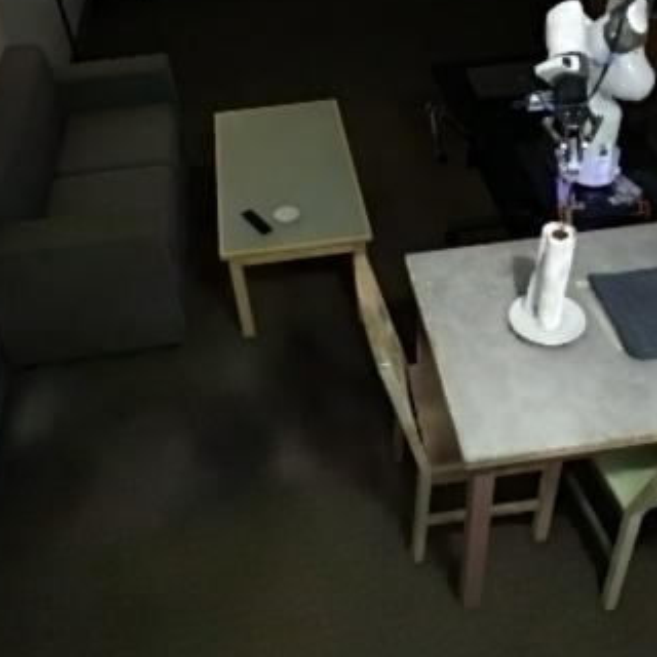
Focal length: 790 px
### Which one is more in the foreground, the white paper towel roll @ <553, 269> or the spot at pixel <643, 269>?
the white paper towel roll @ <553, 269>

### How far is the spot at pixel <643, 269> to the dark blue placemat @ <649, 315>?
18 centimeters

### What depth does the camera see the spot at pixel <553, 456> at?
177 centimeters

### Please give distance of the white paper towel roll @ <553, 269> from the chair @ <438, 426>.
59 centimeters

### How far is the white plate @ <528, 329> located from the spot at pixel <319, 592>?
102 centimeters

### If you stretched a string from the spot at pixel <62, 504> straight to the spot at pixel <397, 302>, how long would it be?
149 centimeters

### Camera-to-spot at pixel <155, 596> range?
240 centimeters

